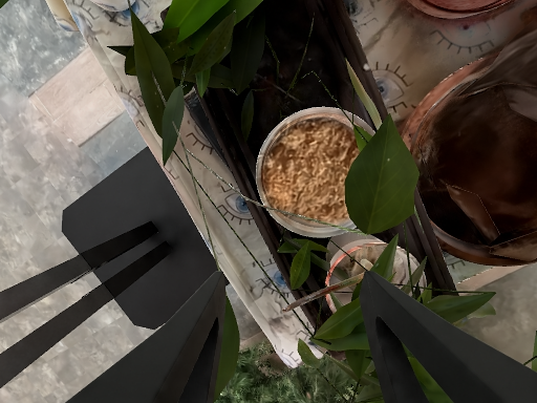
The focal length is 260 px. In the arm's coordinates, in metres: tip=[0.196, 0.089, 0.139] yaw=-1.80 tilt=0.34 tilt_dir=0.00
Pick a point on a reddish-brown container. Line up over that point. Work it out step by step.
Reddish-brown container: at (512, 247)
Spot straight below the gripper: (290, 206)
Gap right in the picture ≈ 0.254 m
Gap up in the picture ≈ -0.056 m
Picture right, in the arm's axes = (cos(yaw), sin(yaw)) = (cos(-1.80), sin(-1.80)) = (-0.227, -0.974)
Picture up, in the arm's axes = (-sin(yaw), cos(yaw)) = (0.974, -0.227)
Move = gap right × picture right + gap up × picture up = 0.254 × (-0.227, -0.974) + (-0.056) × (0.974, -0.227) = (-0.112, -0.235) m
New position = tip + move = (0.196, 0.089) + (-0.112, -0.235) = (0.084, -0.146) m
Length of the move = √((-0.112)² + (-0.235)²) = 0.260 m
Already lined up (within 0.02 m)? 0.260 ≥ 0.02, so no
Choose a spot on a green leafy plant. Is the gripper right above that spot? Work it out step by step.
Green leafy plant: at (369, 200)
Spot straight below the gripper: (290, 206)
Gap right in the picture ≈ 0.032 m
Gap up in the picture ≈ 0.027 m
Picture right, in the arm's axes = (cos(yaw), sin(yaw)) = (cos(-1.80), sin(-1.80)) = (-0.227, -0.974)
Picture up, in the arm's axes = (-sin(yaw), cos(yaw)) = (0.974, -0.227)
Move = gap right × picture right + gap up × picture up = 0.032 × (-0.227, -0.974) + 0.027 × (0.974, -0.227) = (0.019, -0.037) m
New position = tip + move = (0.196, 0.089) + (0.019, -0.037) = (0.215, 0.052) m
Length of the move = √(0.019² + (-0.037)²) = 0.042 m
Lined up (within 0.02 m)? 0.042 ≥ 0.02, so no
